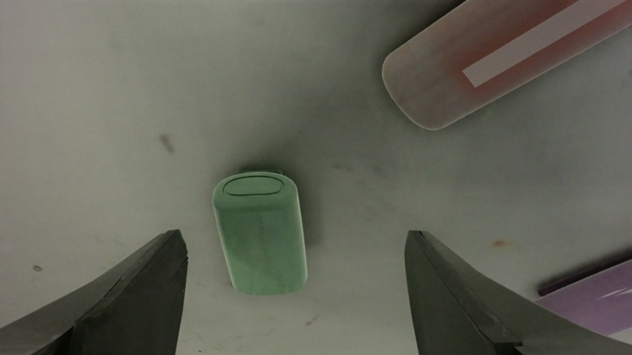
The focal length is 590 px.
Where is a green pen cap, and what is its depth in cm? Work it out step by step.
Location: (250, 238)
Edge pixels: (220, 238), (302, 226)
Size in pixels = √((302 − 220)² + (238 − 226)²) = 83 px
Actual size ≈ 2.3 cm
Distance = focal length × actual size / size in pixels = 590 × 2.3 / 83 = 16.3 cm
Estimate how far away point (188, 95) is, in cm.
15.1
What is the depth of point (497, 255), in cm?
19.6
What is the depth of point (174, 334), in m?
0.14
